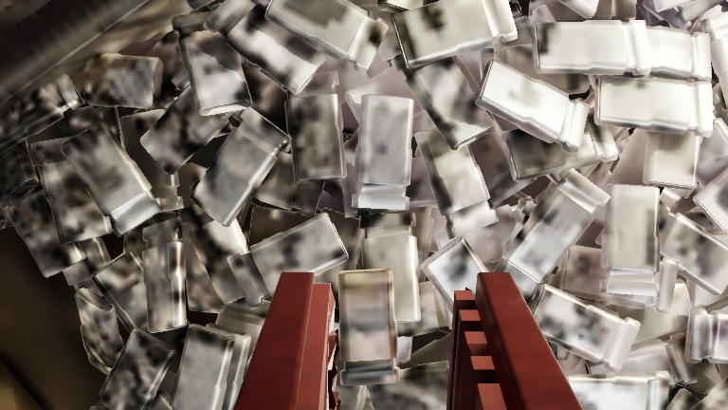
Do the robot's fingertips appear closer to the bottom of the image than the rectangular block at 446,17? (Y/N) Y
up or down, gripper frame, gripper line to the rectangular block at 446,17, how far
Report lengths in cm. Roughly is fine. 4 up
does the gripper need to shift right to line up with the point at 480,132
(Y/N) Y
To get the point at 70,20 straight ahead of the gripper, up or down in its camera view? up
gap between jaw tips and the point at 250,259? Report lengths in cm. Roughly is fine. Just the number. 3
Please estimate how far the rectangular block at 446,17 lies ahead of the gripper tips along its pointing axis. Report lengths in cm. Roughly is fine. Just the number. 3
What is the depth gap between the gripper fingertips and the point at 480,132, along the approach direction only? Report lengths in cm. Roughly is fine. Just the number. 3
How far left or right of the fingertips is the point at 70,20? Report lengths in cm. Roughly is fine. 5 to the left
